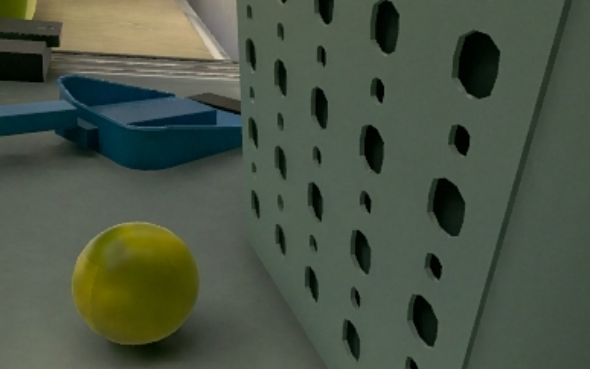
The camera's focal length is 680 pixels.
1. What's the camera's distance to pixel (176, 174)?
413 mm
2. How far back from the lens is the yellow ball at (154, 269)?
230 mm
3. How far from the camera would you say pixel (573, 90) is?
113 mm
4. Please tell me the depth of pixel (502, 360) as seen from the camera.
141 mm
